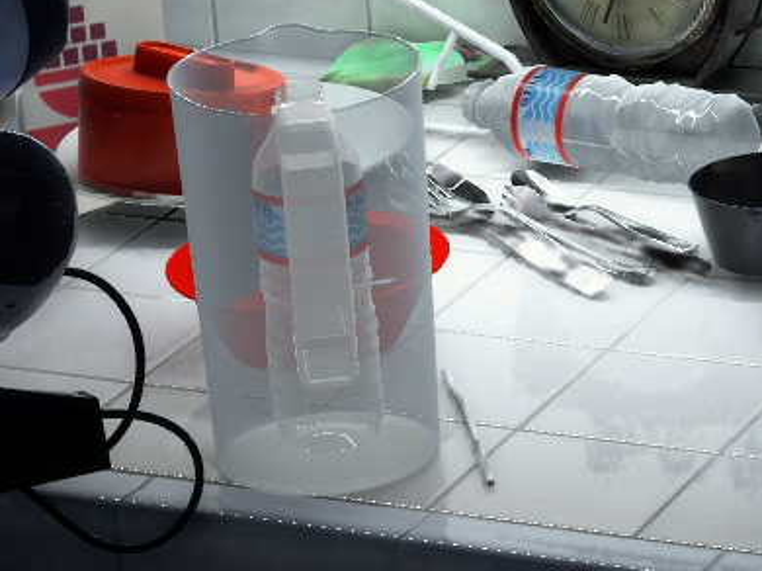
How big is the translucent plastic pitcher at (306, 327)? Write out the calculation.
Actual size ~ 24.2 cm
Endpoints: (291, 23), (315, 496)
Size in the image = sqrt((315 - 291)**2 + (496 - 23)**2) = 474 px
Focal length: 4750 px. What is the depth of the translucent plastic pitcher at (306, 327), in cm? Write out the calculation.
Depth = focal length * actual size / size in the image = 4750 * 24.2 / 474 = 242.5 cm
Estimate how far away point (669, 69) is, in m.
2.820
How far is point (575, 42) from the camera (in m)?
2.834
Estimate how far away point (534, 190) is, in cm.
271.8
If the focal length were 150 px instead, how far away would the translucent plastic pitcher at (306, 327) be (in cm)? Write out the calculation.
Depth = focal length * actual size / size in the image = 150 * 24.2 / 474 = 7.7 cm
